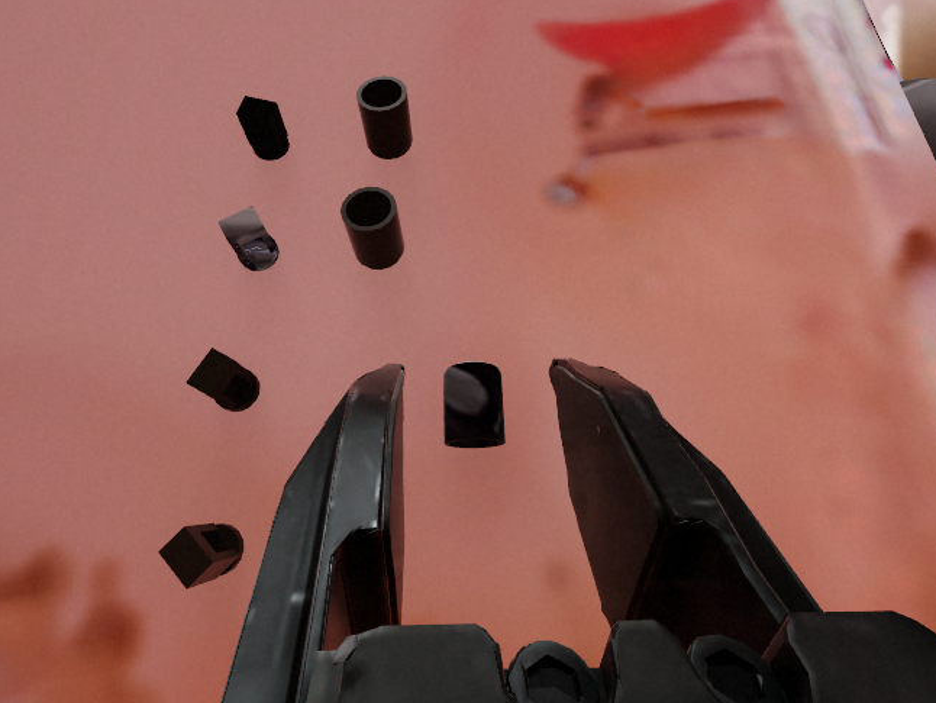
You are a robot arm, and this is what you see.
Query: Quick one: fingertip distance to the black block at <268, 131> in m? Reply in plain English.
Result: Around 0.098 meters to the black block at <268, 131>.
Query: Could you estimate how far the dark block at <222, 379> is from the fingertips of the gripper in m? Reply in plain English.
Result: It measures 0.059 meters.
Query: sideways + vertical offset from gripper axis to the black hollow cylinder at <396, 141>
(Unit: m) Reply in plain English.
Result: In gripper coordinates, pointing the fingers straight at the black hollow cylinder at <396, 141> calls for a shift of 0.020 meters left and 0.035 meters up.
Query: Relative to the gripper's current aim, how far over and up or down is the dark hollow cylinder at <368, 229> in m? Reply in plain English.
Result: Move 0.025 meters left and 0.020 meters up to align with the dark hollow cylinder at <368, 229>.
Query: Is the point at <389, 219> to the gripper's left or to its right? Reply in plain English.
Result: Should be left.
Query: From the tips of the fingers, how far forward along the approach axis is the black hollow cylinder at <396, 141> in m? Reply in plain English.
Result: 0.070 meters in the pointing direction.
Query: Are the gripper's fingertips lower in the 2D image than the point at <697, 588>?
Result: No.
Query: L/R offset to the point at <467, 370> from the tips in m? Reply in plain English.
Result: Probably 0.001 meters left.
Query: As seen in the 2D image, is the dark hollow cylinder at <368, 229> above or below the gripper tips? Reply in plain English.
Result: The dark hollow cylinder at <368, 229> appears above the gripper tips in the 2D image.
